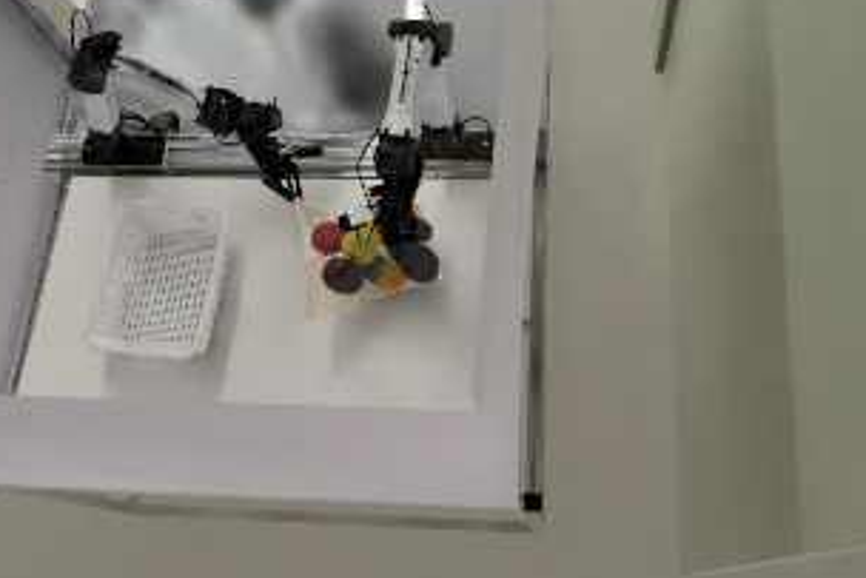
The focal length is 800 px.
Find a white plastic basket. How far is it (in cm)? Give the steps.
Pixel: (109, 343)
Opposite edges: (142, 355), (175, 202)
Span in the image = sqrt((175 - 142)**2 + (355 - 202)**2) = 157 px
Physical span ~ 35.5 cm
Distance from the camera = focal length * physical span / span in the image = 800 * 35.5 / 157 = 180.9 cm
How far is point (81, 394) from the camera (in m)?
1.77
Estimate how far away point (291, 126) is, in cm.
193.6
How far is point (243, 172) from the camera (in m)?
1.93
